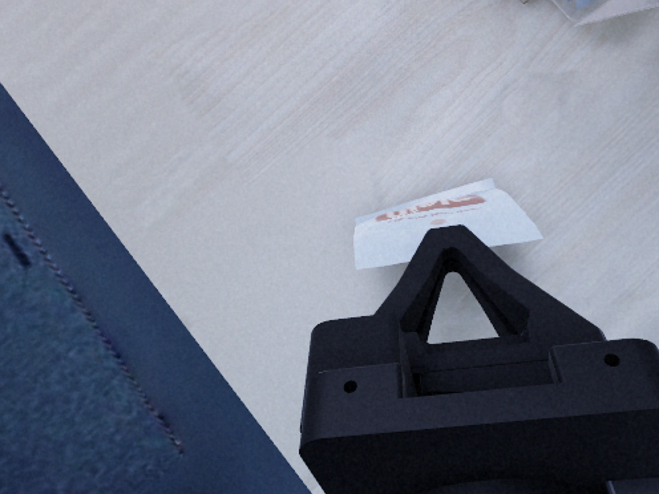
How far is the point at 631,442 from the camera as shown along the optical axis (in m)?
0.079

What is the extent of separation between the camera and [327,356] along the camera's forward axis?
3.87 inches

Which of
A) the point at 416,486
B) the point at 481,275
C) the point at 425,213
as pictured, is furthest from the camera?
the point at 425,213

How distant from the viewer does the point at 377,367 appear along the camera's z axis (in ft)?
0.293

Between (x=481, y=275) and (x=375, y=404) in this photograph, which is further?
(x=481, y=275)

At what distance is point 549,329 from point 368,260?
72 millimetres

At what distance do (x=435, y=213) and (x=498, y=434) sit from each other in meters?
0.125

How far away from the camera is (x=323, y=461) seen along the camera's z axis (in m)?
0.089

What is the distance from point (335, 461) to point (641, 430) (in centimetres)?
5.2

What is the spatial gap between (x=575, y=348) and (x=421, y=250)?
91 millimetres

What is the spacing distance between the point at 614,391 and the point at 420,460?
0.115 ft

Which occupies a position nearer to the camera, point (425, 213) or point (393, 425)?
point (393, 425)

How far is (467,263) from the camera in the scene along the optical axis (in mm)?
162

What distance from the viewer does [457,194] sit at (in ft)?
0.720

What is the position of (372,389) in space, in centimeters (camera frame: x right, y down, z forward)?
(0.8, 2.5, 8.6)

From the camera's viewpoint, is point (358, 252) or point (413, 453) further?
point (358, 252)

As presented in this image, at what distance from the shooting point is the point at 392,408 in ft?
0.272

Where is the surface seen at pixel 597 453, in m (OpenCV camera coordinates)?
(0.047, 0.036, 0.082)

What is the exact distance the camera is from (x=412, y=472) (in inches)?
3.56

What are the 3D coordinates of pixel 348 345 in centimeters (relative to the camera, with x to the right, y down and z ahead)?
(0.4, 2.0, 9.9)

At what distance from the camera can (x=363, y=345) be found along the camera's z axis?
0.098 m

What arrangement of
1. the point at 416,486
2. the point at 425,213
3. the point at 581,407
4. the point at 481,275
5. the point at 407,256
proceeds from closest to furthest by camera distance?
the point at 581,407 → the point at 416,486 → the point at 481,275 → the point at 407,256 → the point at 425,213
